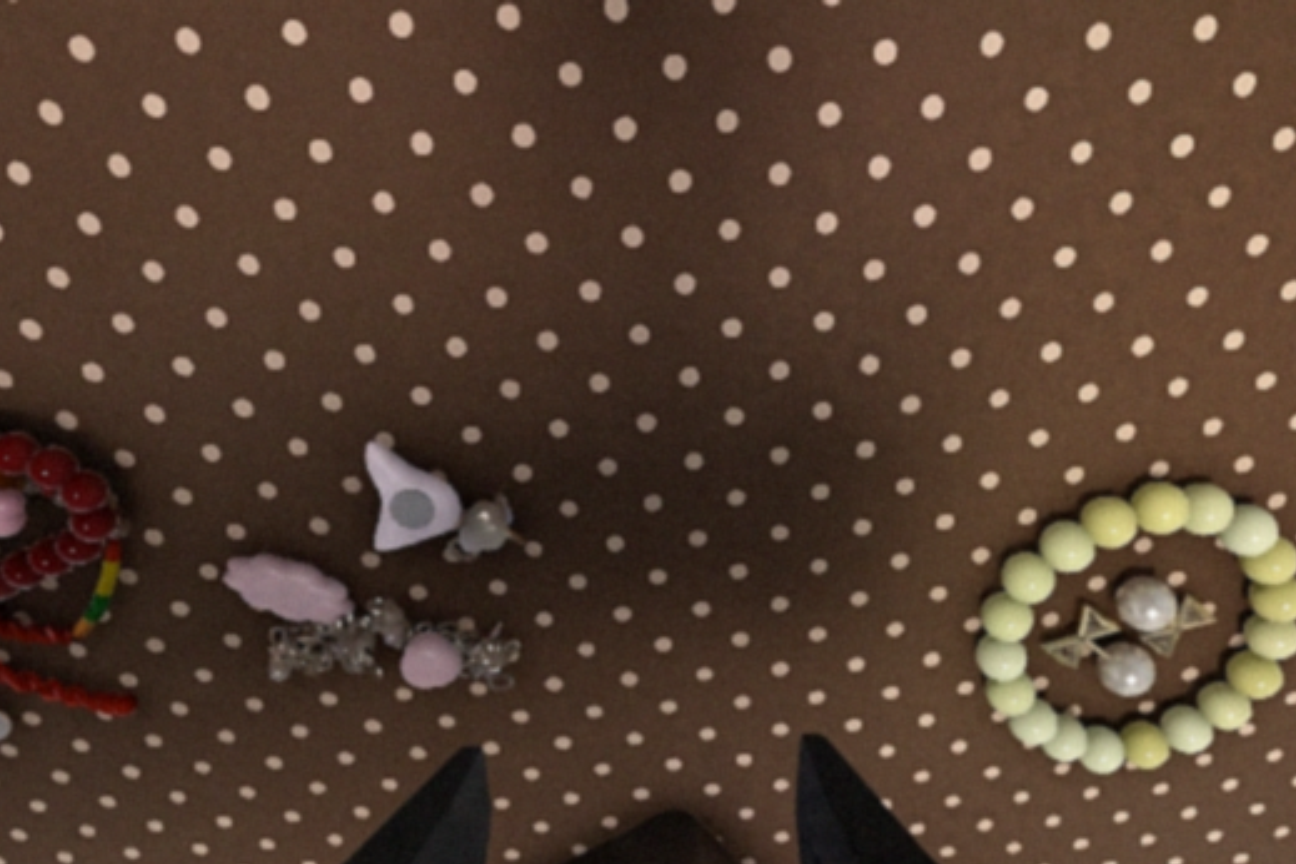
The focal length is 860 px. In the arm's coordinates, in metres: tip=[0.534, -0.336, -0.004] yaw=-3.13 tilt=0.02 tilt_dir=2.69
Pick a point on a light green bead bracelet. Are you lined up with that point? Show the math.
Light green bead bracelet: at (1254, 558)
Spot straight below the gripper: (645, 537)
Gap right in the picture ≈ 0.123 m
Gap up in the picture ≈ -0.001 m
Picture right, in the arm's axes = (cos(yaw), sin(yaw)) = (cos(-3.13), sin(-3.13)) = (-1.000, -0.012)
Picture up, in the arm's axes = (-sin(yaw), cos(yaw)) = (0.012, -1.000)
Move = gap right × picture right + gap up × picture up = 0.123 × (-1.000, -0.012) + (-0.001) × (0.012, -1.000) = (-0.123, 0.000) m
Target = tip + move = (0.534, -0.336) + (-0.123, 0.000) = (0.411, -0.336) m
Length of the move = √((-0.123)² + 0.000²) = 0.123 m
Lined up (within 0.02 m)? 0.123 ≥ 0.02, so no
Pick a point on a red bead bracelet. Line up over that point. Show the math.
Red bead bracelet: at (81, 550)
Spot straight below the gripper: (645, 537)
Gap right in the picture ≈ -0.106 m
Gap up in the picture ≈ 0.005 m
Picture right, in the arm's axes = (cos(yaw), sin(yaw)) = (cos(-3.13), sin(-3.13)) = (-1.000, -0.012)
Picture up, in the arm's axes = (-sin(yaw), cos(yaw)) = (0.012, -1.000)
Move = gap right × picture right + gap up × picture up = -0.106 × (-1.000, -0.012) + 0.005 × (0.012, -1.000) = (0.106, -0.004) m
Target = tip + move = (0.534, -0.336) + (0.106, -0.004) = (0.640, -0.340) m
Length of the move = √(0.106² + (-0.004)²) = 0.106 m
Lined up before the move (within 0.02 m)? 0.106 ≥ 0.02, so no
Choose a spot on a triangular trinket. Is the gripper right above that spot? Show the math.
Triangular trinket: at (430, 503)
Spot straight below the gripper: (645, 537)
Gap right in the picture ≈ -0.041 m
Gap up in the picture ≈ 0.012 m
Picture right, in the arm's axes = (cos(yaw), sin(yaw)) = (cos(-3.13), sin(-3.13)) = (-1.000, -0.012)
Picture up, in the arm's axes = (-sin(yaw), cos(yaw)) = (0.012, -1.000)
Move = gap right × picture right + gap up × picture up = -0.041 × (-1.000, -0.012) + 0.012 × (0.012, -1.000) = (0.041, -0.012) m
Target = tip + move = (0.534, -0.336) + (0.041, -0.012) = (0.575, -0.348) m
Length of the move = √(0.041² + (-0.012)²) = 0.043 m
Lined up (within 0.02 m)? 0.043 ≥ 0.02, so no
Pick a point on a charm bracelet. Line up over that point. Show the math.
Charm bracelet: at (323, 600)
Spot straight below the gripper: (645, 537)
Gap right in the picture ≈ -0.065 m
Gap up in the picture ≈ -0.011 m
Picture right, in the arm's axes = (cos(yaw), sin(yaw)) = (cos(-3.13), sin(-3.13)) = (-1.000, -0.012)
Picture up, in the arm's axes = (-sin(yaw), cos(yaw)) = (0.012, -1.000)
Move = gap right × picture right + gap up × picture up = -0.065 × (-1.000, -0.012) + (-0.011) × (0.012, -1.000) = (0.065, 0.012) m
Target = tip + move = (0.534, -0.336) + (0.065, 0.012) = (0.599, -0.324) m
Length of the move = √(0.065² + 0.012²) = 0.066 m
Lined up before the move (within 0.02 m)? 0.066 ≥ 0.02, so no
